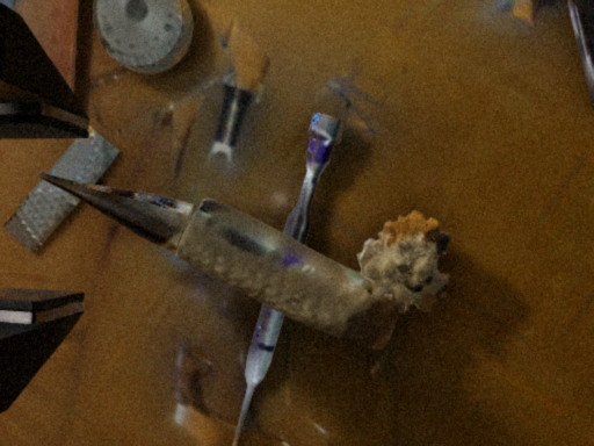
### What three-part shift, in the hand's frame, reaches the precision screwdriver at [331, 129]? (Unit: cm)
right by 7.3, up by 2.6, forward by 3.8

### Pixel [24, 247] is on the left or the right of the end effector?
left

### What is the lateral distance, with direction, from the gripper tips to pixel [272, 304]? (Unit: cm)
right by 5.7

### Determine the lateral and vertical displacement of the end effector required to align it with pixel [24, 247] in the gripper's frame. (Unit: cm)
left by 3.4, down by 1.1

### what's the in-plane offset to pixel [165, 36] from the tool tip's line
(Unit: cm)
right by 2.0, up by 5.8

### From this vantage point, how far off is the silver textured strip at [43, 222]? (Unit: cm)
21.9

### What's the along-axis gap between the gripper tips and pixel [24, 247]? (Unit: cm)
4.6

